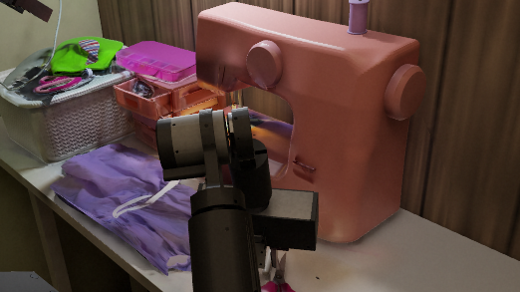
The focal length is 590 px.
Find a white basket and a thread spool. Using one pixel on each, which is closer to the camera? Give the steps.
White basket: at (23, 101), depth ~ 117.8 cm
Thread spool: at (357, 8), depth ~ 87.5 cm
Comparison: 87.5 < 117.8
Closer: thread spool
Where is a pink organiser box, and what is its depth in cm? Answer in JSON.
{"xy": [141, 53], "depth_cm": 129.4}
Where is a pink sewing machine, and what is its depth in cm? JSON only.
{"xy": [330, 88], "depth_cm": 86.8}
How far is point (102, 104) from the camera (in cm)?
126.3
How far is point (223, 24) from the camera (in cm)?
102.2
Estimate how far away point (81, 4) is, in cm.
153.4
